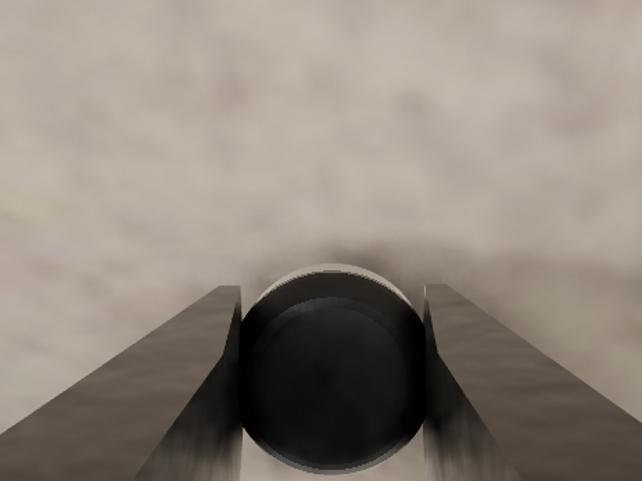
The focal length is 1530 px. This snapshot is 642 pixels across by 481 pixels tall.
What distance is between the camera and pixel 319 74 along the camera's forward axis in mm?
115

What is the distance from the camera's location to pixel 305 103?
11.6 cm

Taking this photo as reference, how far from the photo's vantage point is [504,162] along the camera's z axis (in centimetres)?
11.8

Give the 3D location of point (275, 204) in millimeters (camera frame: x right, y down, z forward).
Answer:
(-4, -3, 123)

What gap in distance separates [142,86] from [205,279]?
2.0 cm

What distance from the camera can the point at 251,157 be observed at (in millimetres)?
120

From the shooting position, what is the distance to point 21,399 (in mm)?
141

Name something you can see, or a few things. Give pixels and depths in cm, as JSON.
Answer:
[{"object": "black cap", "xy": [350, 397], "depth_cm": 10.6}]

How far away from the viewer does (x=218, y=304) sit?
0.341ft

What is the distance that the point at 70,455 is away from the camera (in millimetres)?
78

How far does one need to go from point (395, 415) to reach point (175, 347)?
19 mm

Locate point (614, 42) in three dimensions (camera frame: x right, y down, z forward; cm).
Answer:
(2.1, -1.4, 11.0)

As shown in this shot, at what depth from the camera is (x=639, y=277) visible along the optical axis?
0.406ft
